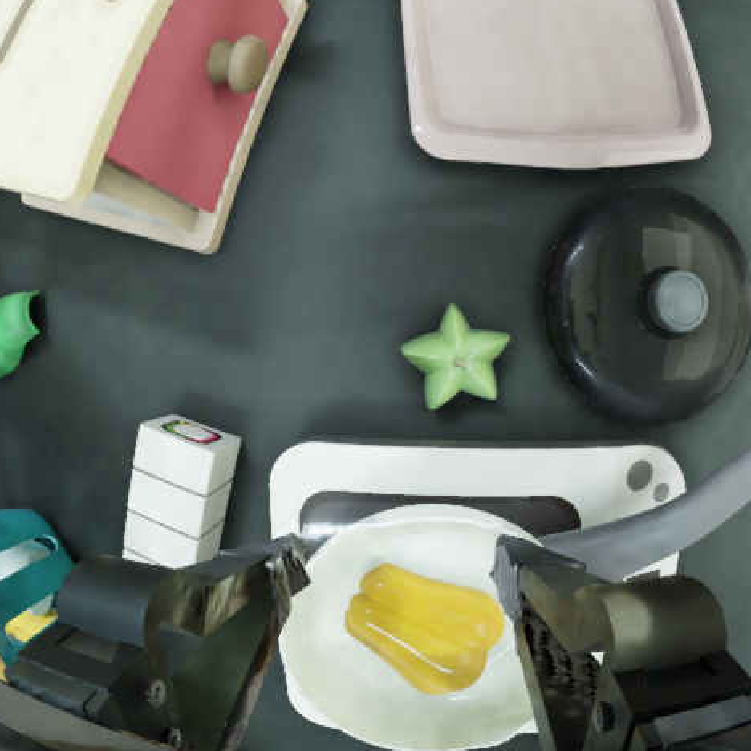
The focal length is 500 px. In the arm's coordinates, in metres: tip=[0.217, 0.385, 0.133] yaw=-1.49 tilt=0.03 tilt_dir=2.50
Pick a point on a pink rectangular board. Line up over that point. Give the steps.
Pink rectangular board: pixel (498, 26)
Going straight down, the gripper lands at: (409, 512)
Error right in the picture ≈ 0.041 m
Error up in the picture ≈ 0.223 m
Picture right, in the arm's axes = (cos(yaw), sin(yaw)) = (cos(-1.49), sin(-1.49)) = (0.081, -0.997)
Picture up, in the arm's axes = (-sin(yaw), cos(yaw)) = (0.997, 0.081)
Move = error right * picture right + error up * picture up = 0.041 * (0.081, -0.997) + 0.223 * (0.997, 0.081) = (0.226, -0.023) m
New position = tip + move = (0.217, 0.385) + (0.226, -0.023) = (0.443, 0.362) m
Length of the move = sqrt(0.226^2 + (-0.023)^2) = 0.227 m
Lined up to begin with (within 0.02 m)? 0.227 >= 0.02, so no
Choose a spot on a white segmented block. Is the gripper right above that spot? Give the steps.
White segmented block: pixel (150, 533)
Going straight down, the gripper lands at: (409, 512)
Error right in the picture ≈ -0.123 m
Error up in the picture ≈ -0.029 m
Picture right, in the arm's axes = (cos(yaw), sin(yaw)) = (cos(-1.49), sin(-1.49)) = (0.081, -0.997)
Picture up, in the arm's axes = (-sin(yaw), cos(yaw)) = (0.997, 0.081)
Move = error right * picture right + error up * picture up = -0.123 * (0.081, -0.997) + (-0.029) * (0.997, 0.081) = (-0.039, 0.120) m
New position = tip + move = (0.217, 0.385) + (-0.039, 0.120) = (0.178, 0.505) m
Length of the move = sqrt((-0.039)^2 + 0.120^2) = 0.126 m
Lined up (within 0.02 m)? 0.126 >= 0.02, so no
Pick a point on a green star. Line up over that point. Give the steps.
Green star: pixel (458, 365)
Going straight down, the gripper lands at: (409, 512)
Error right in the picture ≈ 0.017 m
Error up in the picture ≈ 0.053 m
Picture right, in the arm's axes = (cos(yaw), sin(yaw)) = (cos(-1.49), sin(-1.49)) = (0.081, -0.997)
Picture up, in the arm's axes = (-sin(yaw), cos(yaw)) = (0.997, 0.081)
Move = error right * picture right + error up * picture up = 0.017 * (0.081, -0.997) + 0.053 * (0.997, 0.081) = (0.054, -0.013) m
New position = tip + move = (0.217, 0.385) + (0.054, -0.013) = (0.271, 0.372) m
Length of the move = sqrt(0.054^2 + (-0.013)^2) = 0.056 m
Lined up to begin with (within 0.02 m)? 0.056 >= 0.02, so no
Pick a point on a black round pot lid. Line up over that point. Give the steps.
Black round pot lid: pixel (684, 340)
Going straight down, the gripper lands at: (409, 512)
Error right in the picture ≈ 0.122 m
Error up in the picture ≈ 0.061 m
Picture right, in the arm's axes = (cos(yaw), sin(yaw)) = (cos(-1.49), sin(-1.49)) = (0.081, -0.997)
Picture up, in the arm's axes = (-sin(yaw), cos(yaw)) = (0.997, 0.081)
Move = error right * picture right + error up * picture up = 0.122 * (0.081, -0.997) + 0.061 * (0.997, 0.081) = (0.071, -0.117) m
New position = tip + move = (0.217, 0.385) + (0.071, -0.117) = (0.288, 0.268) m
Length of the move = sqrt(0.071^2 + (-0.117)^2) = 0.137 m
Lined up to begin with (within 0.02 m)? 0.137 >= 0.02, so no
